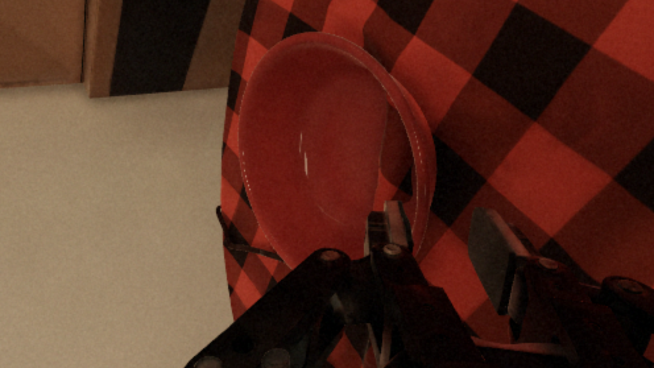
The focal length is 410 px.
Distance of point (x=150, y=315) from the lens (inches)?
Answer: 23.4 in
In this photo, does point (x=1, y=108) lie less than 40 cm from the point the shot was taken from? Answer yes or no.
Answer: no
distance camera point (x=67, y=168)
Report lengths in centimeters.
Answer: 64.7 cm
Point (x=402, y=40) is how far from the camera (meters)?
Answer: 0.235 m
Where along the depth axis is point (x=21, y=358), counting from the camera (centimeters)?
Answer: 49.5 cm
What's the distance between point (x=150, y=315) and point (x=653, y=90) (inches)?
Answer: 24.4 in
